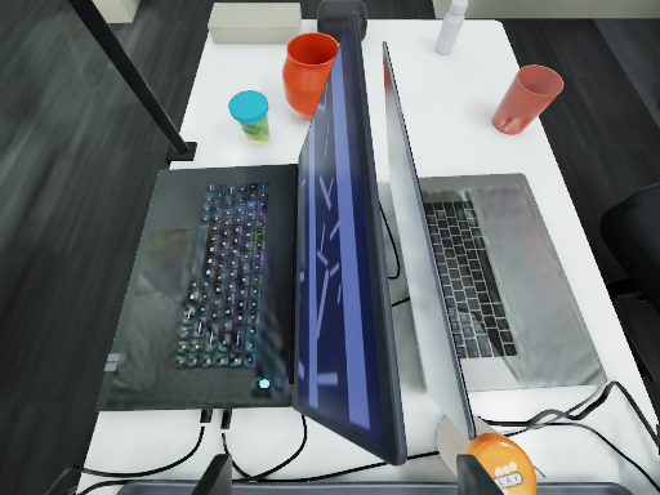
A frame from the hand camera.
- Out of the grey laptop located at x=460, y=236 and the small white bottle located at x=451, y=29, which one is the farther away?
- The small white bottle
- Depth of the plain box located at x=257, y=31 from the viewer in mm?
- Around 662 mm
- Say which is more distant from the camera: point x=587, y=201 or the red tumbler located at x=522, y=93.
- Point x=587, y=201
